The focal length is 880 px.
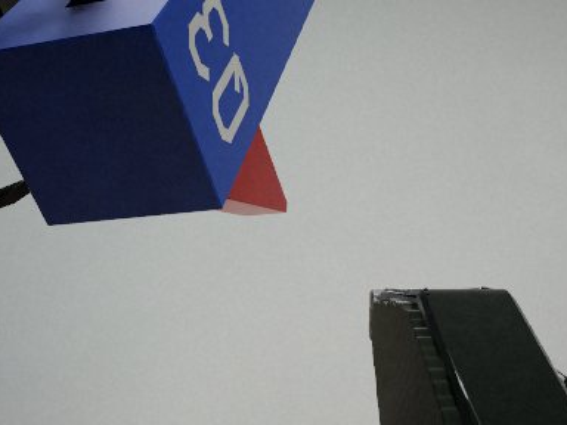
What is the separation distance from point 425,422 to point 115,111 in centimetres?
7.6

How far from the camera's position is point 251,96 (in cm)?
14.5

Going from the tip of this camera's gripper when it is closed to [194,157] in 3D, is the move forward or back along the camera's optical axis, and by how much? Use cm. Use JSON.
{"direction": "forward", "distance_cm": 2.4}

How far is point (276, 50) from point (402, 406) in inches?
3.89

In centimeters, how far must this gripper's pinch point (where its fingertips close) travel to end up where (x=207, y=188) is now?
3.0

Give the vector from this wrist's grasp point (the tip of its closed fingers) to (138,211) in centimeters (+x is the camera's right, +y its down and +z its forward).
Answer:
(-1.0, -1.1, 3.2)

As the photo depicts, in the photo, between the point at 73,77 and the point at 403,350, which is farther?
the point at 73,77

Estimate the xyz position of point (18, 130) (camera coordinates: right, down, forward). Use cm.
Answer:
(-3.8, -1.2, 12.8)

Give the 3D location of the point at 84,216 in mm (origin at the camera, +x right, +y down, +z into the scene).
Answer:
(-31, 1, 136)

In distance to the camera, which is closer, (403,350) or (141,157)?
(403,350)

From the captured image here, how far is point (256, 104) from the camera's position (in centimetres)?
14.7

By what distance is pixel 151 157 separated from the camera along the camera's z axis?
0.414ft

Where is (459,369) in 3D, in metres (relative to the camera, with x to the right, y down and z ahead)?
(0.011, 0.010, 0.057)

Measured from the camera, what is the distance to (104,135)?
0.412 ft

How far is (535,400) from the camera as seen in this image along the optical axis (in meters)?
0.053

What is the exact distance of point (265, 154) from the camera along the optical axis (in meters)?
0.179

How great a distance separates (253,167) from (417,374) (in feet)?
0.364

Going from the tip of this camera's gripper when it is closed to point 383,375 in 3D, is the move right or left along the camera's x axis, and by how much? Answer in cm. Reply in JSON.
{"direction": "right", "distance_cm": 2.1}

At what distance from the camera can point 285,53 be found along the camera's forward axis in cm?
16.4

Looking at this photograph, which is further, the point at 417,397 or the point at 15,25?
the point at 15,25

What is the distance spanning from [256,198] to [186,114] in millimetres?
53

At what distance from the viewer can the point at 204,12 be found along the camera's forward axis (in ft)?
0.425

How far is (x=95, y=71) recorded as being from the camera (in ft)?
0.391

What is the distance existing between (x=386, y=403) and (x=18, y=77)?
0.232 ft
